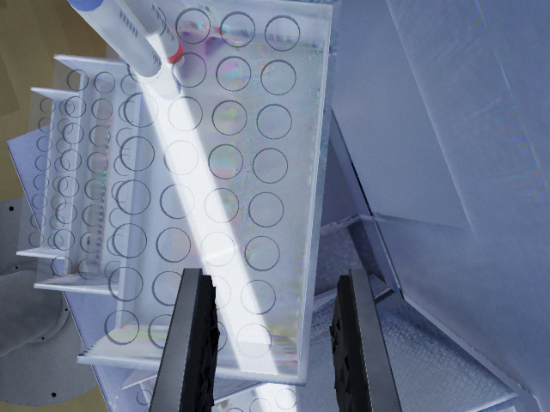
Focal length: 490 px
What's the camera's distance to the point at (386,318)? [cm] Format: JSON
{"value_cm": 33.2}
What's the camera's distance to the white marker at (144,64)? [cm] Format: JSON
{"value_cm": 17.5}
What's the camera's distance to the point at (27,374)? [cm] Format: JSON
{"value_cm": 118.7}
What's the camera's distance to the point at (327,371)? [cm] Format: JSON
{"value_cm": 27.9}
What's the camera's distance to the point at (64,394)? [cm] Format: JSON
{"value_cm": 118.5}
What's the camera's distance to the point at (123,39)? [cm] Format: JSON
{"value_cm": 15.0}
